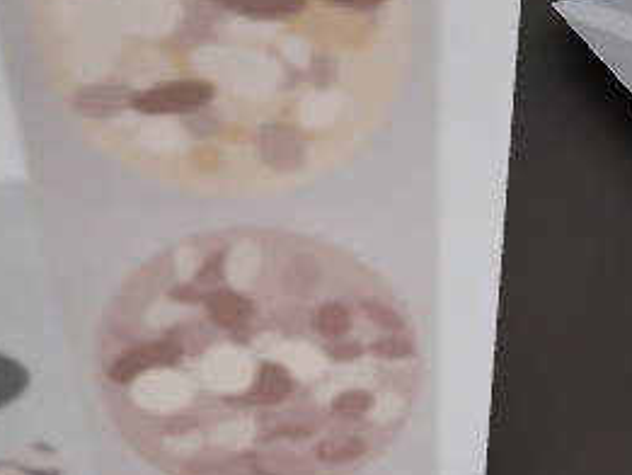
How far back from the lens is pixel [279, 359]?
18.3 cm
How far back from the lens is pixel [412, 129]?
16.0 cm
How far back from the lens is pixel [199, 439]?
19.2 cm
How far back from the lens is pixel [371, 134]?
16.1 cm
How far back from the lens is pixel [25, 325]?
17.8 cm
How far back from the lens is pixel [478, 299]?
17.7 cm
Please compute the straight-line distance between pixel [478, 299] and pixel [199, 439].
4.1 cm
